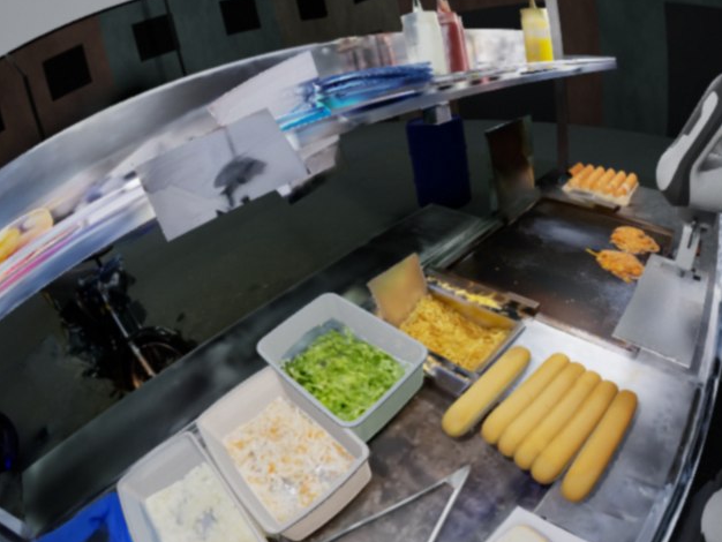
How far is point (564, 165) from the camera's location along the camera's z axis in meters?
1.36

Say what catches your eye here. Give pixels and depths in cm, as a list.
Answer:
- flat silver metal sheet (671, 335): 44.8 cm
- bread roll (532, 448): 44.5 cm

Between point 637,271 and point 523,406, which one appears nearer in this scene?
point 523,406

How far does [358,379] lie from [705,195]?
682mm

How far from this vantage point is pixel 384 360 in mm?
697

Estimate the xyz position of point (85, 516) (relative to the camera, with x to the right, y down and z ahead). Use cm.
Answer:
(-55.1, 46.2, 46.7)

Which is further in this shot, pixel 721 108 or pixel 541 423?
pixel 541 423

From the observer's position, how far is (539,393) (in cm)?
52.4

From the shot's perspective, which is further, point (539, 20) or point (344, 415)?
point (539, 20)

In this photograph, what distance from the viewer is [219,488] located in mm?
539

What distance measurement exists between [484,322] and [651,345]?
1.313 ft

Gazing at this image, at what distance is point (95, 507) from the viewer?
485mm

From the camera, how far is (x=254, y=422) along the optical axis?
2.175 feet

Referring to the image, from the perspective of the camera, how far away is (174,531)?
476mm

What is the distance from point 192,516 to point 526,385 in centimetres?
62.3

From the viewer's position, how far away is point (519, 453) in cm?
45.0

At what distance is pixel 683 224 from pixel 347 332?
723 mm

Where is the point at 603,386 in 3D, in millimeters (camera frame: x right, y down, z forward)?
(393, 186, 489)
